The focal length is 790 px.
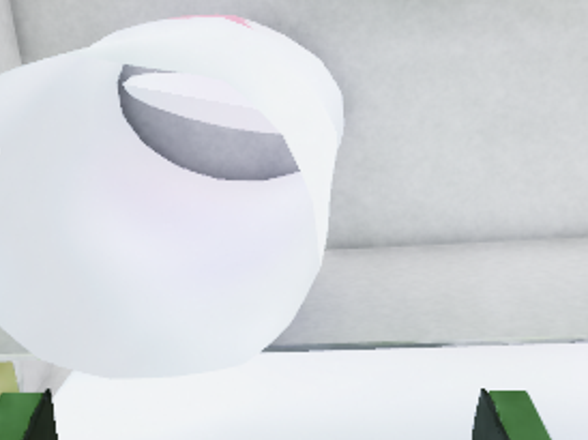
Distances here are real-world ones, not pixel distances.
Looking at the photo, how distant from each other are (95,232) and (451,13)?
0.164 metres

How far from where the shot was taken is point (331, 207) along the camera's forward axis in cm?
35.0

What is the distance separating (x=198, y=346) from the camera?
8.97 inches

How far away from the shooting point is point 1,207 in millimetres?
232

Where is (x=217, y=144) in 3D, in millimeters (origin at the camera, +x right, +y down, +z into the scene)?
(-33, -33, 345)

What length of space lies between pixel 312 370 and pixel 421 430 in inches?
1.92

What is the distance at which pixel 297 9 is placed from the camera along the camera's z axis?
1.053 ft

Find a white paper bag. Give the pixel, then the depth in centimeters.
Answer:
[198, 299], 25.9 centimeters

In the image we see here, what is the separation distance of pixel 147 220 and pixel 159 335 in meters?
0.078

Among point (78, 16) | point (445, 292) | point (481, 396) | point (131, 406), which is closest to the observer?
point (481, 396)

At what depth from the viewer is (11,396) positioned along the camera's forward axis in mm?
141

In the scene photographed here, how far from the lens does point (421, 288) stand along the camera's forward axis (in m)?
0.312

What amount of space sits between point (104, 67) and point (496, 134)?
0.163 m

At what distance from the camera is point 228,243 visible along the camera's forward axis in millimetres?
301

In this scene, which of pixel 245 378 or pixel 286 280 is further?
pixel 245 378

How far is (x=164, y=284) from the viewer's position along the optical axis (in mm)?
268

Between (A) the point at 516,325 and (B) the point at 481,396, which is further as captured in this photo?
(A) the point at 516,325

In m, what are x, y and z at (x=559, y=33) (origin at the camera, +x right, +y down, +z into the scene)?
(0.106, -0.075, 0.315)
